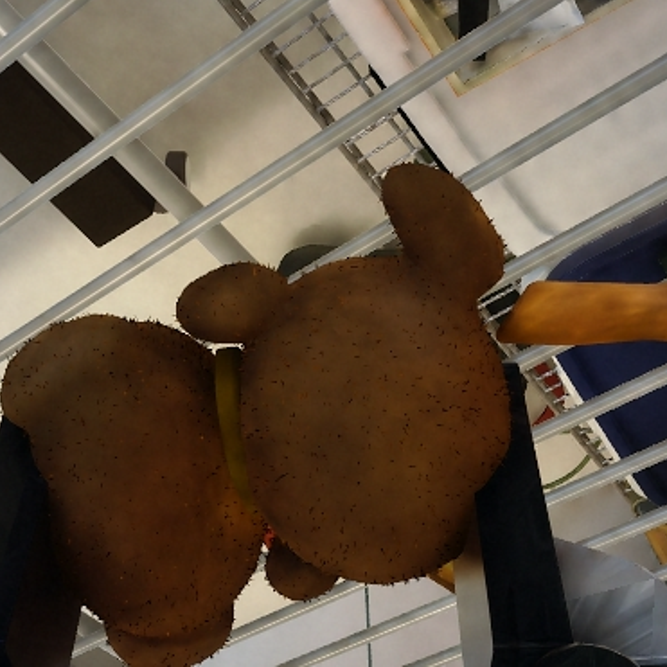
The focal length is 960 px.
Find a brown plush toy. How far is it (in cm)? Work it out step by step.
Location: (157, 536)
Edges: (50, 521), (501, 349)
Size in the image = √((501 - 50)² + (521 - 349)²) = 483 px
Actual size ≈ 5.0 cm
Depth = focal length · actual size / size in the image = 960 · 5.0 / 483 = 9.9 cm
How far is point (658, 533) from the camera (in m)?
0.891
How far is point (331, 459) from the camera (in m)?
0.093
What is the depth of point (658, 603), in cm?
9.1
